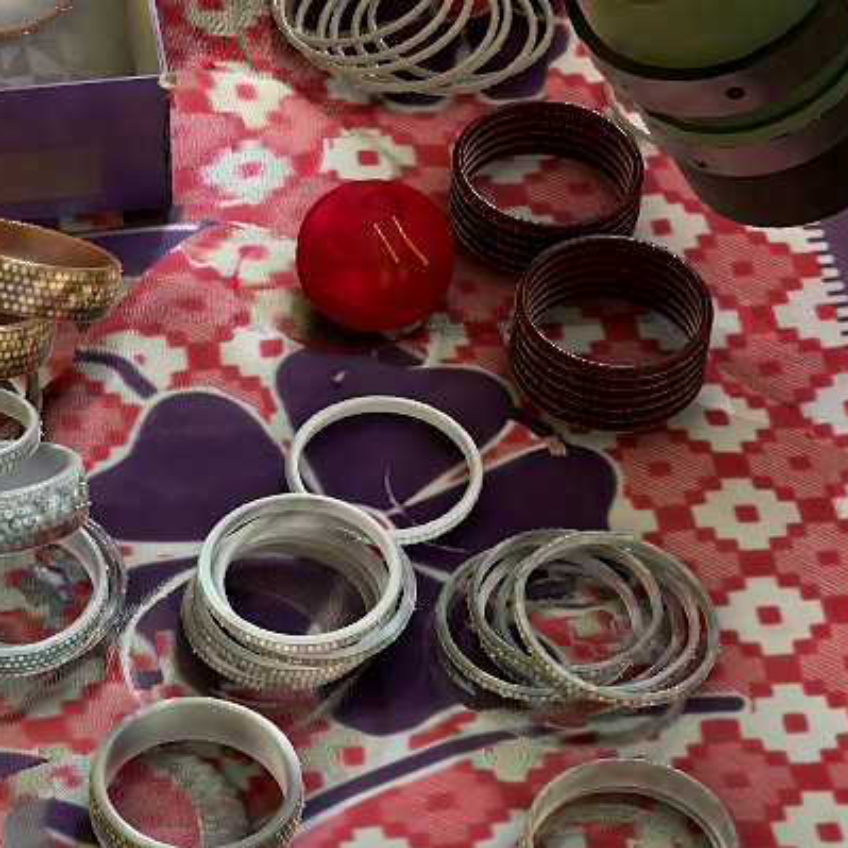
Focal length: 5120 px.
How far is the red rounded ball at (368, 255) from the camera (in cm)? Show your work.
Actual size ≈ 5.3 cm
Opposite edges: (295, 255), (454, 255)
Apparent size = 454 - 295 = 159 px
Depth = focal length * actual size / apparent size = 5120 * 5.3 / 159 = 170.7 cm
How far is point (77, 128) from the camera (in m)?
1.72
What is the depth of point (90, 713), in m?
1.60
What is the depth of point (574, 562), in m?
1.64
